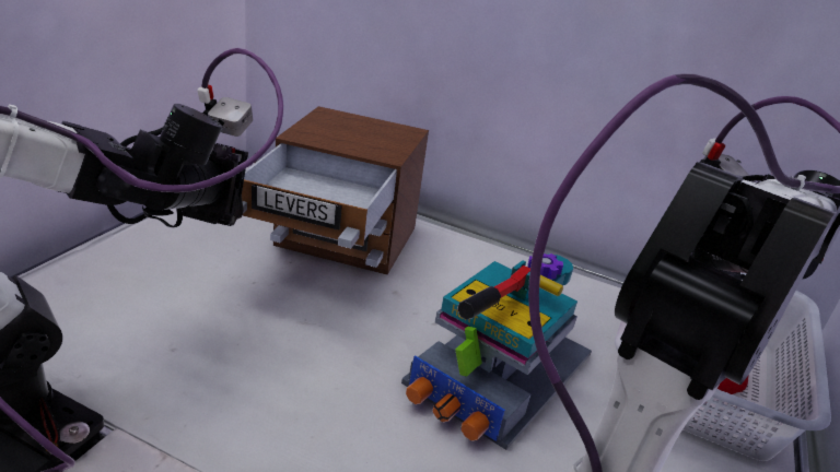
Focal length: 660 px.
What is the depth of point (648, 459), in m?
0.451
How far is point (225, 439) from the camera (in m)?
0.783
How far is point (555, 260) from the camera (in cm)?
93.0
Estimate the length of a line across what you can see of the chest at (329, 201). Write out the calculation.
Actual size ≈ 26.8 cm
Opposite edges: (317, 256), (349, 112)
Size in the image = √((349 - 317)² + (256 - 112)²) = 148 px
